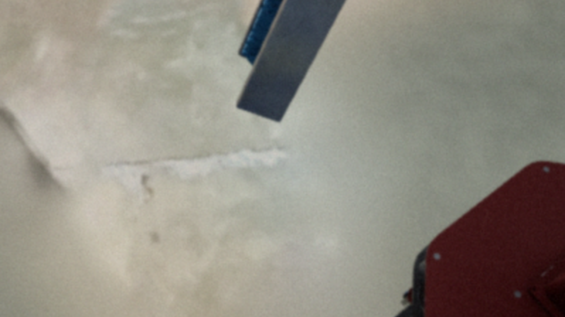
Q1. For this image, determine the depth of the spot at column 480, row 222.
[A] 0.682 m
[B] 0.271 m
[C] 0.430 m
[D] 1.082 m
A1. D

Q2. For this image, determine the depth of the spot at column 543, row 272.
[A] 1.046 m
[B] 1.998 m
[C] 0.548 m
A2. A

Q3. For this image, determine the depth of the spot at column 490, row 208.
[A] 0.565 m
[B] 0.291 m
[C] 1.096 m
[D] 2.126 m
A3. C

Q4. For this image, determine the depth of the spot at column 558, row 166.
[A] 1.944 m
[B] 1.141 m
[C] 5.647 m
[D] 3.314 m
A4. B

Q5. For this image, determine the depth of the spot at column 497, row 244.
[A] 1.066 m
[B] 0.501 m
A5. A

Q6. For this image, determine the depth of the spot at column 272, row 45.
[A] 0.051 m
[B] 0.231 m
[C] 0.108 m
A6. B

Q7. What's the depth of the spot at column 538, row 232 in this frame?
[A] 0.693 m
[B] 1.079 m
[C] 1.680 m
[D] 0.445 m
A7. B

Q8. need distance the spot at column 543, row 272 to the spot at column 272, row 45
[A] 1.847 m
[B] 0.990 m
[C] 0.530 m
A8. B

